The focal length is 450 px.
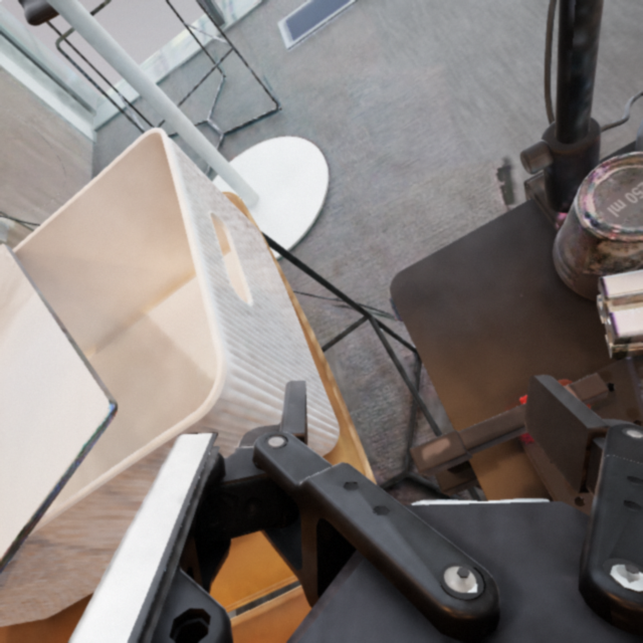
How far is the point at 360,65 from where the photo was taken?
171.2 centimetres

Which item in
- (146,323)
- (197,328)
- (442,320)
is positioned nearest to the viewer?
(442,320)

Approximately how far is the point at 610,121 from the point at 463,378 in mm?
1183

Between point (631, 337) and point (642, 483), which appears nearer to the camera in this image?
point (642, 483)

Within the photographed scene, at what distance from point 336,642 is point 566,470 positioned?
99mm

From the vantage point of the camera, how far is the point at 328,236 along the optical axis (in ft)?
4.745

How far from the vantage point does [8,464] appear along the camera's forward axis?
0.283 metres

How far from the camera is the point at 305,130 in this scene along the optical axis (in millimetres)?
1712

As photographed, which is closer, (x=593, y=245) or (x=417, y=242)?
(x=593, y=245)

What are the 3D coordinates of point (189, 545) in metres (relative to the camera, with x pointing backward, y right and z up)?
(-0.087, -0.026, -0.043)

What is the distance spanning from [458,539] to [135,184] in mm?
431

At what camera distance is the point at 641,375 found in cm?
27.1

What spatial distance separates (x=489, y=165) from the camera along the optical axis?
126.8 centimetres

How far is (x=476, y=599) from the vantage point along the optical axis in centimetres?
6.5

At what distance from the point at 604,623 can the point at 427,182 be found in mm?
1388

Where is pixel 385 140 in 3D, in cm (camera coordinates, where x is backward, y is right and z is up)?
(-149.6, 21.3, 60.6)

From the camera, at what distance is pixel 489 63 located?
55.71 inches
